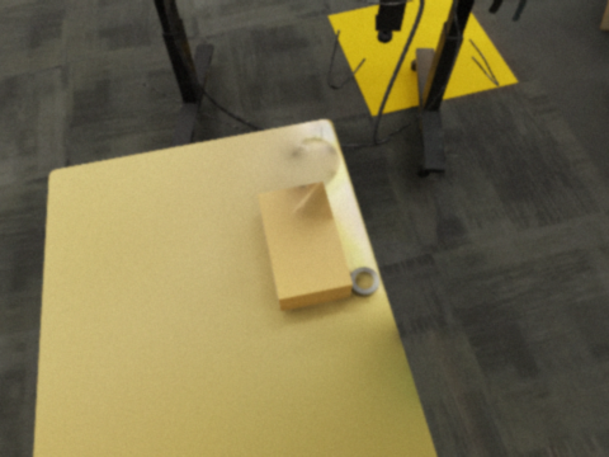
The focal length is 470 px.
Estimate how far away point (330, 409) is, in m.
0.748
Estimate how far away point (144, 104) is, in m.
1.969
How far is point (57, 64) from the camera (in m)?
2.122
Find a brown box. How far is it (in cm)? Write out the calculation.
Position in the image: (298, 234)
Opposite edges: (293, 186), (317, 303)
Size in pixels = sqrt((317 - 293)^2 + (303 - 186)^2) = 119 px
True size ≈ 21.8 cm
Distance = focal length * true size / size in pixels = 470 * 21.8 / 119 = 86.1 cm
